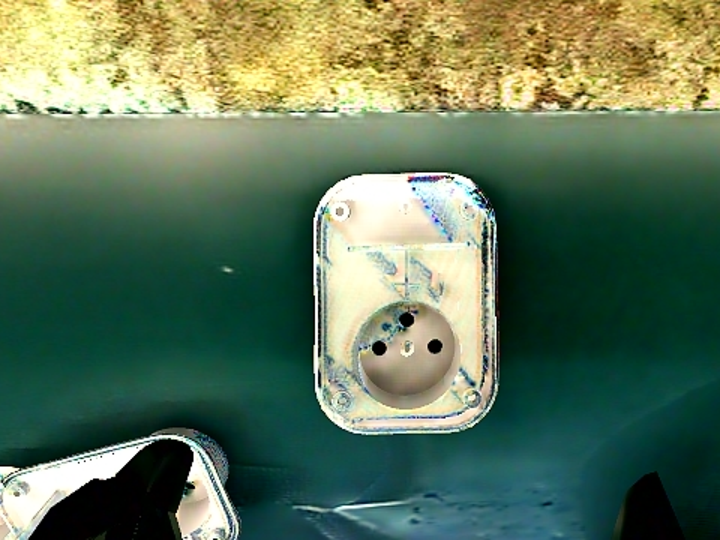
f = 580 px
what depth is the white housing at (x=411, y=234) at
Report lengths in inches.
7.1 in from the camera.

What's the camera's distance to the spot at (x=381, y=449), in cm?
Maybe 23.0 cm.

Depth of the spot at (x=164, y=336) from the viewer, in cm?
Its depth is about 21.2 cm.

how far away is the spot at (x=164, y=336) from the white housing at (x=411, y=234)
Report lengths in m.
Straight line: 0.098 m.

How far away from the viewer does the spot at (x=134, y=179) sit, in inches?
Approximately 7.4 in.

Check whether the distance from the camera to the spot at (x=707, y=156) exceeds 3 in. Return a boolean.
true

